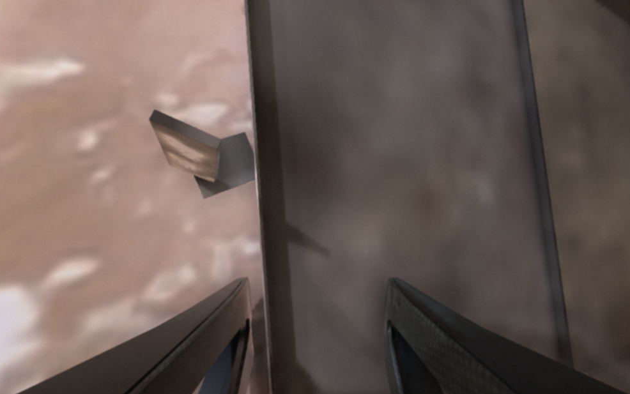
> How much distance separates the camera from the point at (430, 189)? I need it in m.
I'd say 0.103m.
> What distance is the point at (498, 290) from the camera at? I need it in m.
Maybe 0.114m.
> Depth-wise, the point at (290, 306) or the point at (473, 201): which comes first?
The point at (290, 306) is nearer.
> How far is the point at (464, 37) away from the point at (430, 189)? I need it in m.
That's roughly 0.069m.
